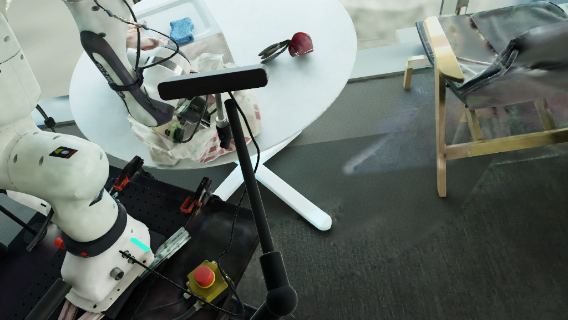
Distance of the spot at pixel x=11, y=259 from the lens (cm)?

Roughly 103 centimetres from the viewpoint.

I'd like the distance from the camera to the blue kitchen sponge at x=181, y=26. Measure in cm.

I'd estimate 125 centimetres.

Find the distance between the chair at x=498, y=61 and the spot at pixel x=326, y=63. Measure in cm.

Close to 51 centimetres.

